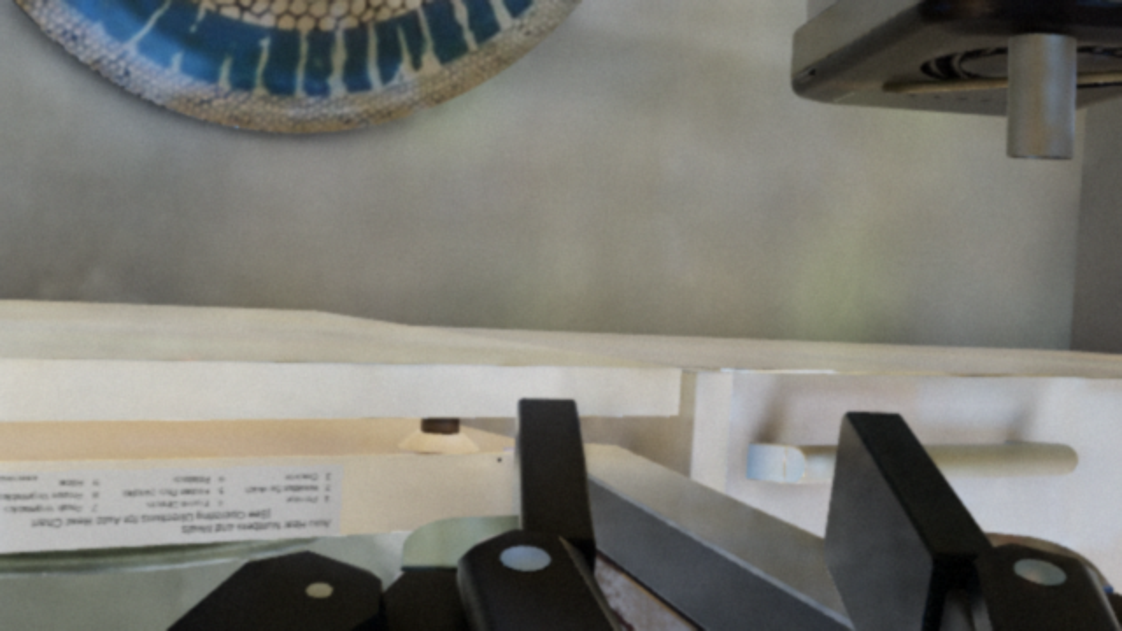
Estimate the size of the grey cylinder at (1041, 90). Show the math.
True size ~ 5.2 cm
Edge pixels: (1040, 159), (1042, 33)
Size in the image = sqrt((1042 - 1040)**2 + (159 - 33)**2) = 126 px
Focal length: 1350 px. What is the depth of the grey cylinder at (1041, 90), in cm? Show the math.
Depth = focal length * true size / size in the image = 1350 * 5.2 / 126 = 55.7 cm
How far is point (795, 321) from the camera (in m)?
1.083
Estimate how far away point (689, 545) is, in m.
0.354
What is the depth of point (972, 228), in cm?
119.4
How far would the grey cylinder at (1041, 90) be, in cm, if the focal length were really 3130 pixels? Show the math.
Depth = focal length * true size / size in the image = 3130 * 5.2 / 126 = 129.2 cm
